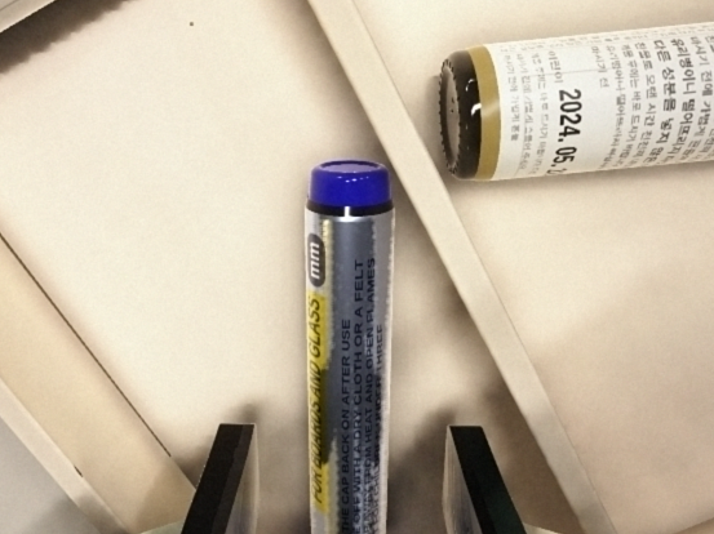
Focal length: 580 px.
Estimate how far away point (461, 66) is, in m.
0.095
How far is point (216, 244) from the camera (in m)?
0.125
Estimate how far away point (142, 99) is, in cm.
11.5
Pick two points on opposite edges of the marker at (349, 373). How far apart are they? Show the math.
Actual size ≈ 1.7 cm
Edge pixels: (307, 373), (389, 373)
Size in pixels = 389 − 307 = 82 px
